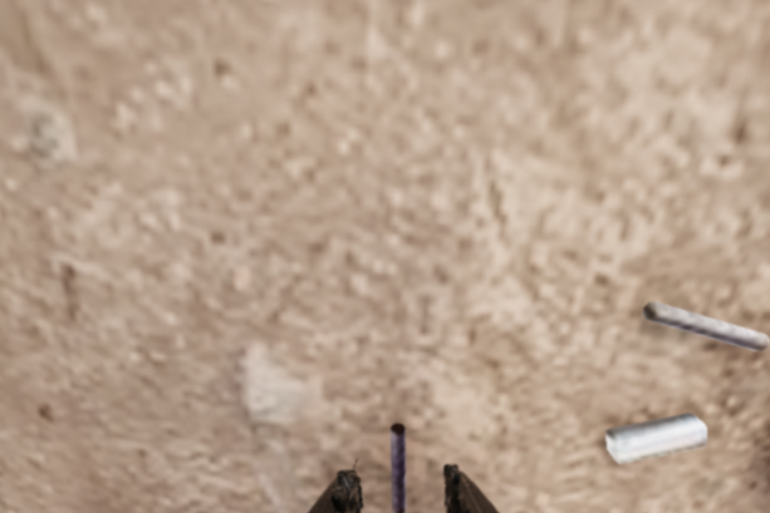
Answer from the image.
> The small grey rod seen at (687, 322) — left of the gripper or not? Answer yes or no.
No
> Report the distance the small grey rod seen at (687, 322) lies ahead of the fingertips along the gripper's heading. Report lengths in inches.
~0.2 inches
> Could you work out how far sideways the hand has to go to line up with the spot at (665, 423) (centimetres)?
6.8 centimetres to the right
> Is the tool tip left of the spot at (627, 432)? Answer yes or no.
Yes
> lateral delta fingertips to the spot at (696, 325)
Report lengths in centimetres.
6.8 centimetres to the right
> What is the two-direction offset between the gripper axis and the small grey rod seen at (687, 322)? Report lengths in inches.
2.6 inches to the right, then 1.6 inches up
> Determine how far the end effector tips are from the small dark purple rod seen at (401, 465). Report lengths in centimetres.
~0.7 centimetres
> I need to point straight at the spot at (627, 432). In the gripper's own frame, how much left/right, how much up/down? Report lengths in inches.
2.3 inches to the right, then 0.4 inches up
